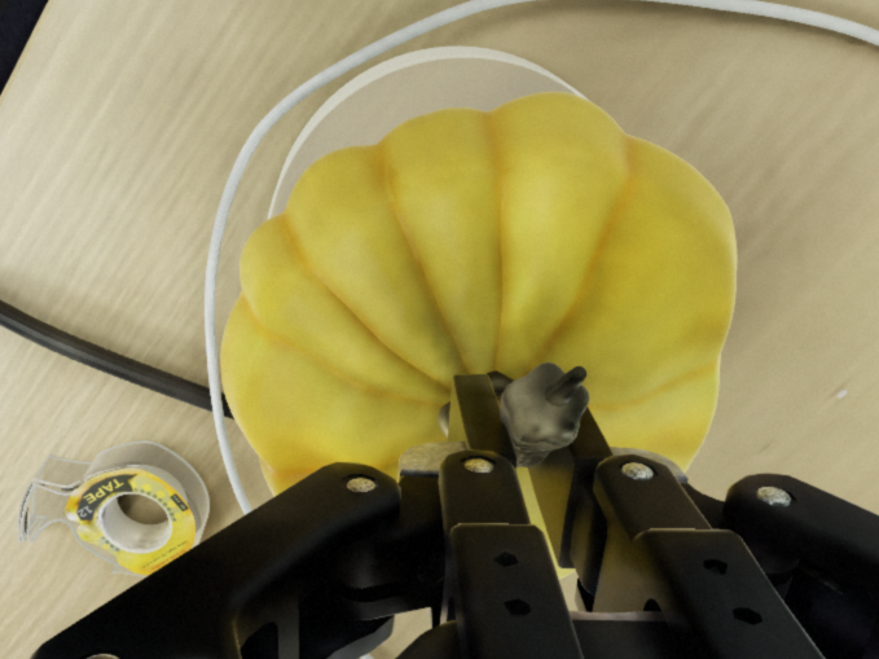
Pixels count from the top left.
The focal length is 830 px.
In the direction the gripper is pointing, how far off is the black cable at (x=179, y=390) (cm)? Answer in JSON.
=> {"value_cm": 12.5}
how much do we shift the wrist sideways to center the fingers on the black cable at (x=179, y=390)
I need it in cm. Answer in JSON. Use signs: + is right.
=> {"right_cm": -10.0}
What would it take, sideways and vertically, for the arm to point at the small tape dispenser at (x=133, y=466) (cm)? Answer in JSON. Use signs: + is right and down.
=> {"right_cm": -12.2, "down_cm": 8.5}
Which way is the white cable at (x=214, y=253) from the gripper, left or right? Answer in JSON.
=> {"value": "left"}
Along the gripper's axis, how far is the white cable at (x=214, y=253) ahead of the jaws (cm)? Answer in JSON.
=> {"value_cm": 11.6}
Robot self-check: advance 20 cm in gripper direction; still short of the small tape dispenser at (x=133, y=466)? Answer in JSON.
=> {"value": false}
